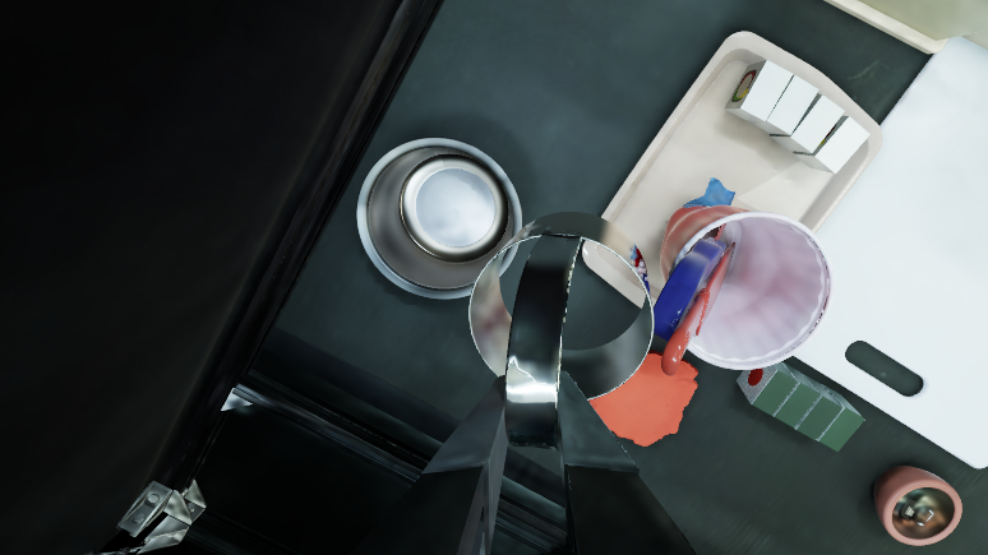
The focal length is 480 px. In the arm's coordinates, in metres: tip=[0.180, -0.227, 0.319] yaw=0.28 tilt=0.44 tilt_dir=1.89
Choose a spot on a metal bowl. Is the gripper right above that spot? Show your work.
Metal bowl: at (434, 222)
Where the gripper would land: (557, 195)
Error right in the picture ≈ -0.103 m
Error up in the picture ≈ -0.024 m
Picture right, in the arm's axes = (cos(yaw), sin(yaw)) = (cos(0.28), sin(0.28)) = (0.961, 0.276)
Picture up, in the arm's axes = (-sin(yaw), cos(yaw)) = (-0.276, 0.961)
Move = error right × picture right + error up × picture up = -0.103 × (0.961, 0.276) + (-0.024) × (-0.276, 0.961) = (-0.092, -0.051) m
New position = tip + move = (0.180, -0.227) + (-0.092, -0.051) = (0.088, -0.278) m
Distance to move = √((-0.092)² + (-0.051)²) = 0.105 m
Lined up (within 0.02 m)? 0.105 ≥ 0.02, so no
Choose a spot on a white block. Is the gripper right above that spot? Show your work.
White block: at (816, 129)
Where the gripper would land: (557, 195)
Error right in the picture ≈ 0.184 m
Error up in the picture ≈ 0.055 m
Picture right, in the arm's axes = (cos(yaw), sin(yaw)) = (cos(0.28), sin(0.28)) = (0.961, 0.276)
Picture up, in the arm's axes = (-sin(yaw), cos(yaw)) = (-0.276, 0.961)
Move = error right × picture right + error up × picture up = 0.184 × (0.961, 0.276) + 0.055 × (-0.276, 0.961) = (0.162, 0.104) m
New position = tip + move = (0.180, -0.227) + (0.162, 0.104) = (0.342, -0.123) m
Distance to move = √(0.162² + 0.104²) = 0.193 m
Lined up (within 0.02 m)? 0.193 ≥ 0.02, so no
